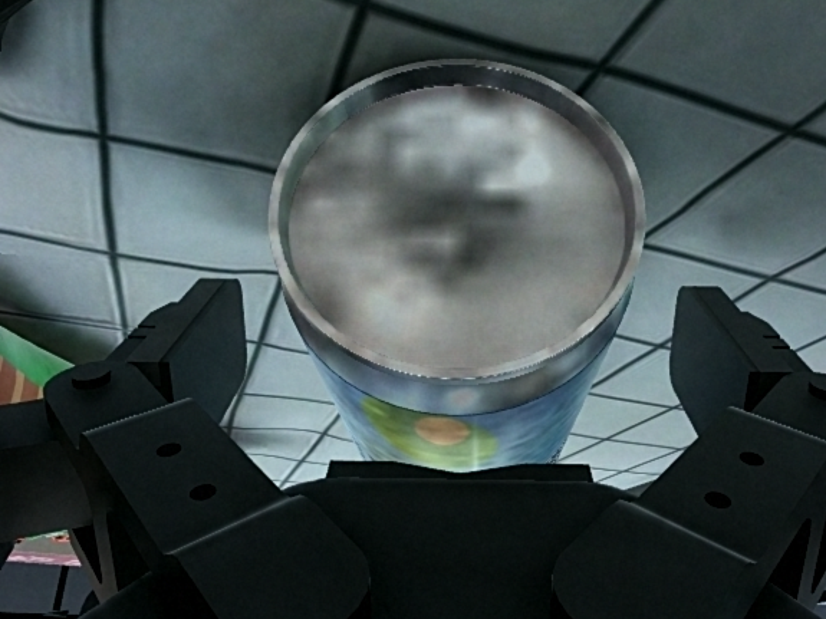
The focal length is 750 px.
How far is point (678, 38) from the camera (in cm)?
11.3
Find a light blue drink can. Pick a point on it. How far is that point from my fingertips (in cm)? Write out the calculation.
Where the fingertips would meet: at (459, 314), depth ≈ 15.4 cm
Light blue drink can: at (467, 256), depth ≈ 10.2 cm
Forward = object depth − fingertip depth = 10.2 − 15.4 = -5.2 cm
Right of the fingertips ≈ 0.1 cm
Down from the fingertips ≈ -1.3 cm
Straight-line distance = √(forward² + right² + down²) = √((-5.2)² + 0.1² + (-1.3)²) = 5.4 cm
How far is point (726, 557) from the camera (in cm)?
6.2
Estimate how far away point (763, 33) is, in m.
0.112
